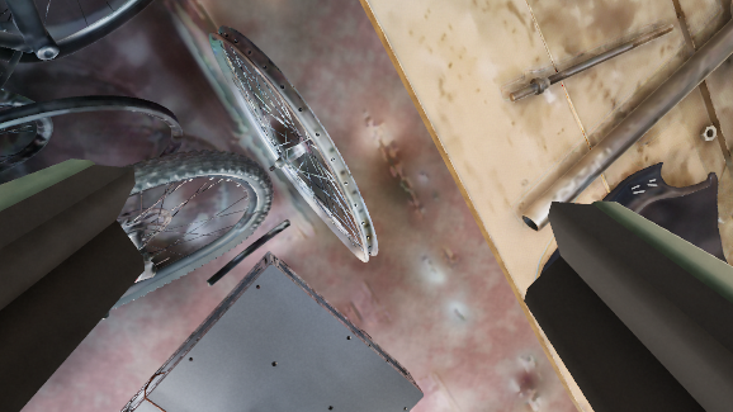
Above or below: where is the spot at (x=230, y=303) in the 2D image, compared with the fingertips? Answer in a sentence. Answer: The spot at (x=230, y=303) appears below the fingertips in the 2D image.
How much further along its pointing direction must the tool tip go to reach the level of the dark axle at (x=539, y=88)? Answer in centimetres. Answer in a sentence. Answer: The remaining forward travel before the fingers are even with the dark axle at (x=539, y=88) is 38.8 cm.
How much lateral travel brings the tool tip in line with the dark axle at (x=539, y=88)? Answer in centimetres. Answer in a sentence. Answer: The lateral move that lines the hand up with the dark axle at (x=539, y=88) is 18.6 cm right.
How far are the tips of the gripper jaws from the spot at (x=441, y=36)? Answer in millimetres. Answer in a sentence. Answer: The distance from the fingertips to the spot at (x=441, y=36) is 404 mm.
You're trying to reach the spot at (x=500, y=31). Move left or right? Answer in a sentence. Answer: With the gripper as reference, the spot at (x=500, y=31) sits to the right.
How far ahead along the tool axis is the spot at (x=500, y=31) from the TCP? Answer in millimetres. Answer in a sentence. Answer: The forward offset of the spot at (x=500, y=31) from the gripper's fingertips along the tool axis is 407 mm.
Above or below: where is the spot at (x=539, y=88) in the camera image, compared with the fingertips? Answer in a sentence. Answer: The spot at (x=539, y=88) appears above the fingertips in the camera image.
